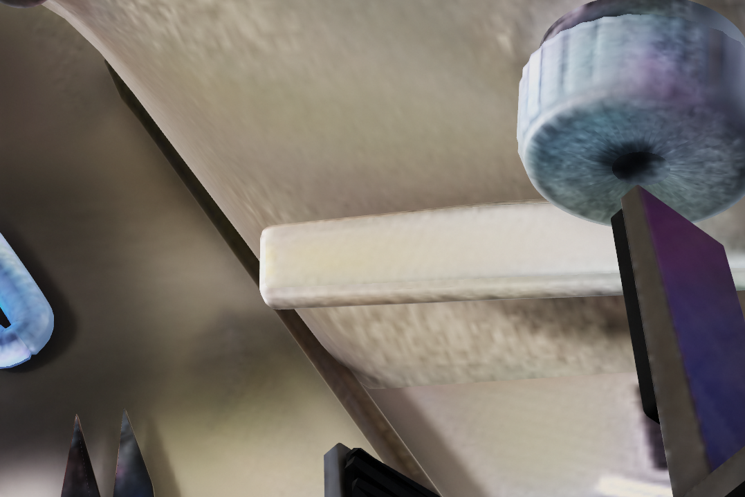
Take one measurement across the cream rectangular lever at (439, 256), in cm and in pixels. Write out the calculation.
Actual span ≈ 1.8 cm
Edge pixels: (437, 207), (441, 302)
Apparent span = √((441 − 437)² + (302 − 207)²) = 95 px
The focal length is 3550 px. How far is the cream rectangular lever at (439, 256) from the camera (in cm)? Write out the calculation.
Depth = focal length × actual span / apparent span = 3550 × 1.8 / 95 = 67.3 cm
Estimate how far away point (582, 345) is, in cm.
70.1
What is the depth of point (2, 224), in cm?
76.4
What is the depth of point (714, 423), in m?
0.52
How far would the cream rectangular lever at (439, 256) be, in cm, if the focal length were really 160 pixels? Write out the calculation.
Depth = focal length × actual span / apparent span = 160 × 1.8 / 95 = 3.0 cm
